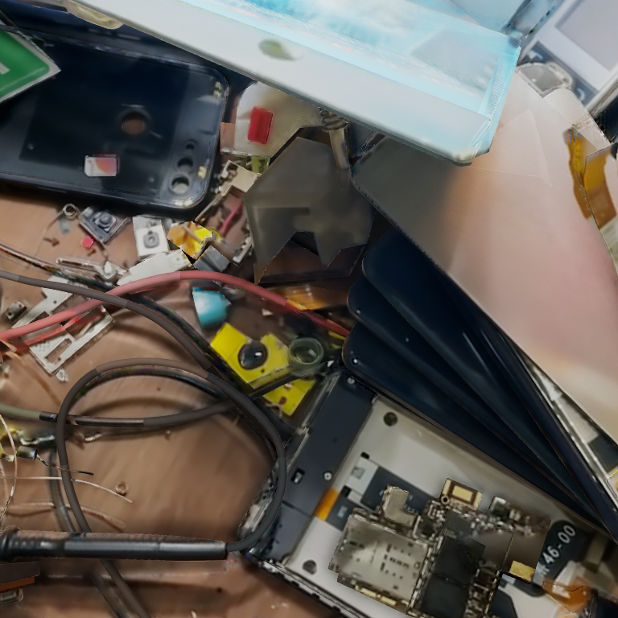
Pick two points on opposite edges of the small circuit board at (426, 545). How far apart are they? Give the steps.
Real size ≈ 5.7 cm
Edges: (350, 515), (501, 575)
Apparent size = √((501 - 350)² + (575 - 515)²) = 162 px
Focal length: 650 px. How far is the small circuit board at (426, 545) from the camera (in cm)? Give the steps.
Depth = focal length × real size / apparent size = 650 × 5.7 / 162 = 22.9 cm
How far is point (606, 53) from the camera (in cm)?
23.8
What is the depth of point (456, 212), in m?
0.214
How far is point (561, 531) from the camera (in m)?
0.234
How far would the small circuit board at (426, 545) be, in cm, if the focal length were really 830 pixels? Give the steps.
Depth = focal length × real size / apparent size = 830 × 5.7 / 162 = 29.2 cm
